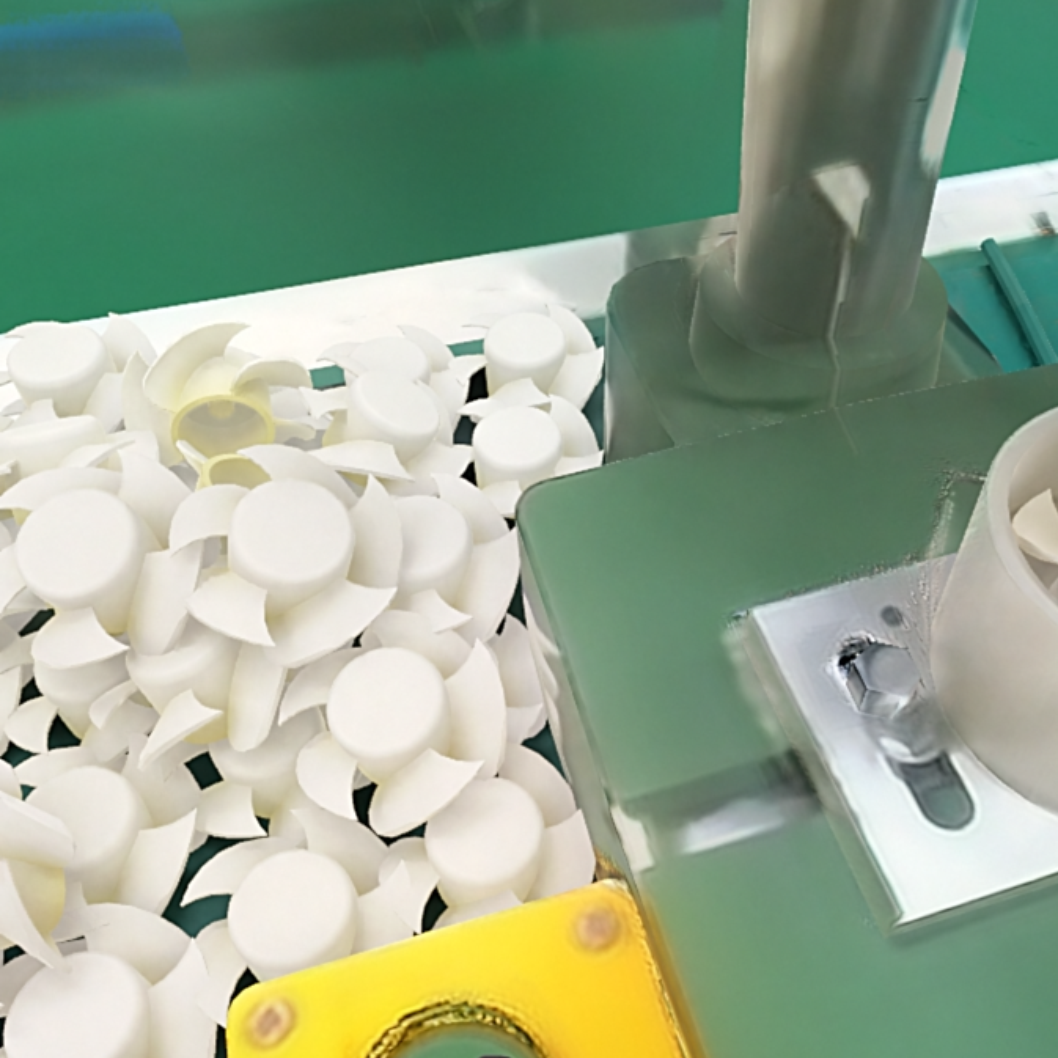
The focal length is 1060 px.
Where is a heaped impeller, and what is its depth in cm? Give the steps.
Position in the image: (418, 720)
Edges: (300, 785), (491, 657)
Span in pixels = √((491 − 300)² + (785 − 657)²) = 230 px
Actual span ≈ 4.6 cm
Distance from the camera = focal length × actual span ÷ span in pixels = 1060 × 4.6 ÷ 230 = 21.2 cm
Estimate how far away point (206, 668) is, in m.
0.216
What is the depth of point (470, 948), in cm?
17.1
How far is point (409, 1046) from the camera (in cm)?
14.9
